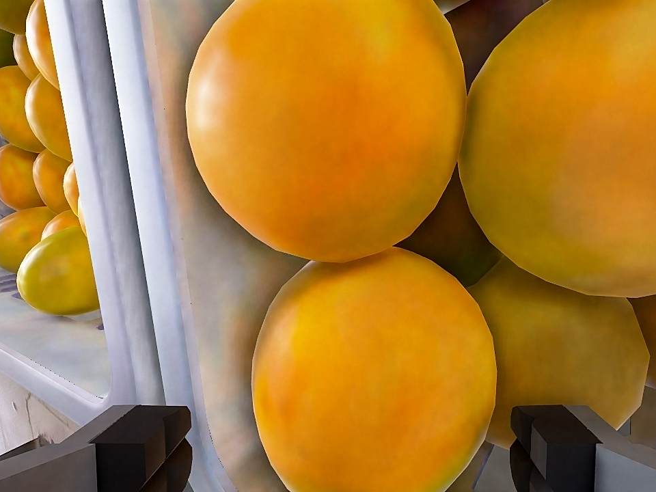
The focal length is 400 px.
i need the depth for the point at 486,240 3.9 inches.
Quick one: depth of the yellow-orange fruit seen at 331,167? Approximately 2.6 inches.
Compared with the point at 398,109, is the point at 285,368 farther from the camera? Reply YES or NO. YES
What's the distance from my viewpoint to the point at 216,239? About 4.2 inches from the camera.
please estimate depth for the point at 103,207 Somewhere near 4.5 inches.
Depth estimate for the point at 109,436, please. Looks like 2.9 inches.
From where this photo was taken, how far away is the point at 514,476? Close to 3.2 inches.
